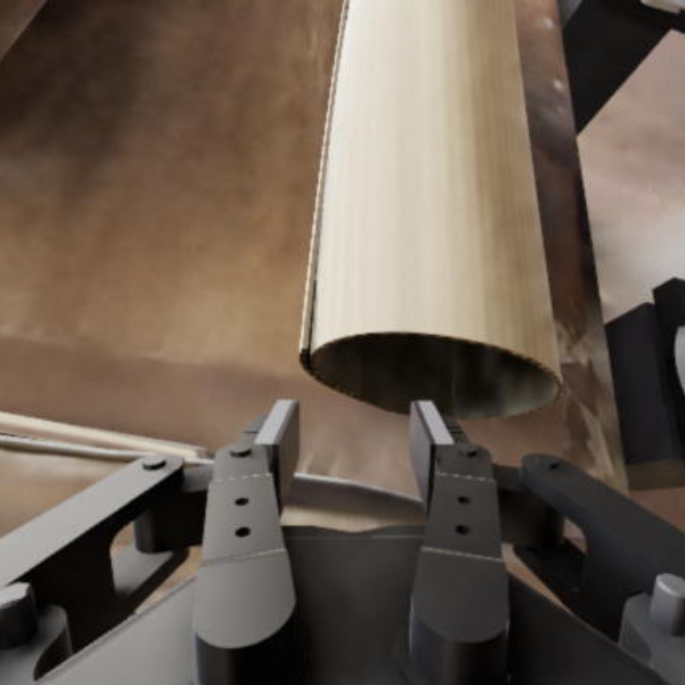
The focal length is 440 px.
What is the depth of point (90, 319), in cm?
26.7
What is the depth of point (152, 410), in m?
0.258
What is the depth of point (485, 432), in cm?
31.1
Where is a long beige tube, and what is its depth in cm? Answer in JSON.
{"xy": [440, 277], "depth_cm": 18.0}
